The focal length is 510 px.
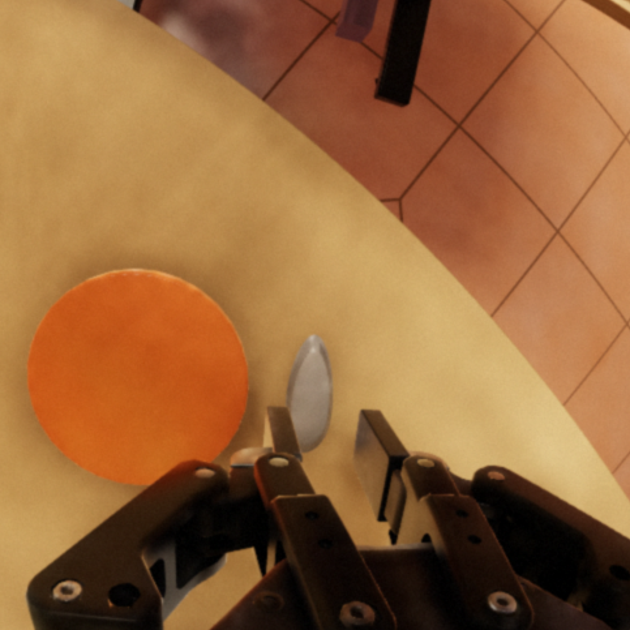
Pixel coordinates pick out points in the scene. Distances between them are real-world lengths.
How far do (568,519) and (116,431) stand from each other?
143 mm

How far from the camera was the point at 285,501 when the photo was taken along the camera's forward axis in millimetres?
94

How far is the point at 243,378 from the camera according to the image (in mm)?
168

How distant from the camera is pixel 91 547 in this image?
7.8cm

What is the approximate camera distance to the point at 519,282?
1.19 meters

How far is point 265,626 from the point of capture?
2.68 inches

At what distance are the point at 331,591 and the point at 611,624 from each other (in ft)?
0.21

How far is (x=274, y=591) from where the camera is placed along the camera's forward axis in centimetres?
7.7

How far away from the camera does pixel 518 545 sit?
0.12 meters

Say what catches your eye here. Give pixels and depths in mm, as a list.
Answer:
- small orange container (132, 382): 162 mm
- teaspoon (315, 378): 196 mm

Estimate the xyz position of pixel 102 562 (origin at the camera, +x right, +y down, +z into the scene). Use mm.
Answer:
(-36, 41, 74)

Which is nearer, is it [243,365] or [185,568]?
[185,568]

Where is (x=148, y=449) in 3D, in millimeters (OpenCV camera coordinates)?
(-58, 46, 168)

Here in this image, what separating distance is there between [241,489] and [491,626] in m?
0.07

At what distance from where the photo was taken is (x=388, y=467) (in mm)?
135

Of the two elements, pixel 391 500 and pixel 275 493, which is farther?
pixel 391 500

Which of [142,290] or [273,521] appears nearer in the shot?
[273,521]

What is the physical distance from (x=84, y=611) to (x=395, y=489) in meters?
0.09
